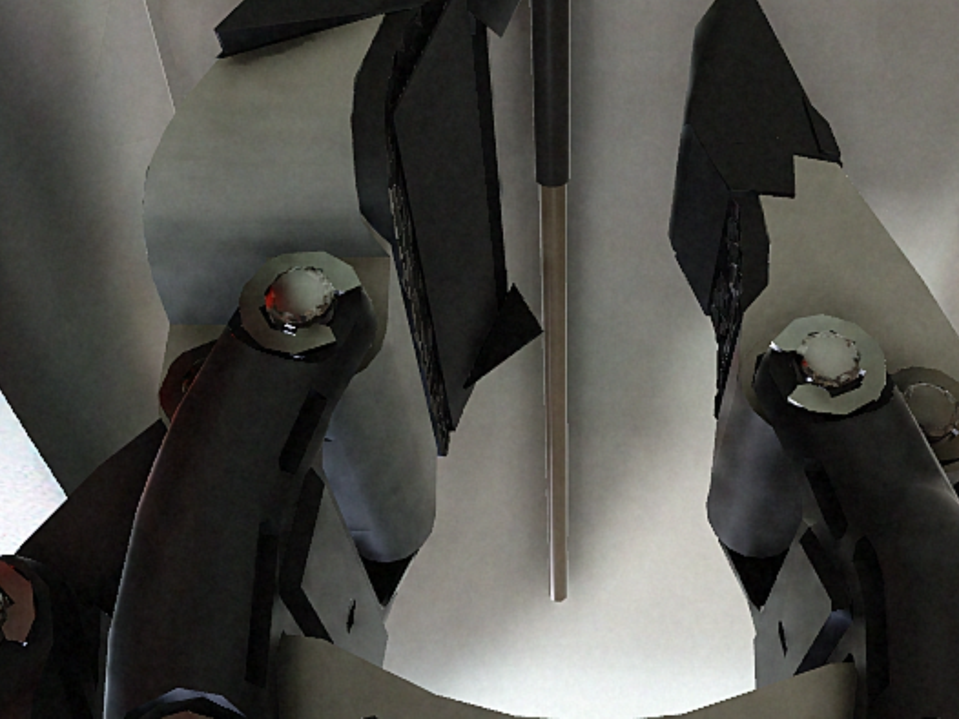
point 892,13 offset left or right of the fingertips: 4 centimeters right
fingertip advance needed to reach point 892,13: 2 centimeters
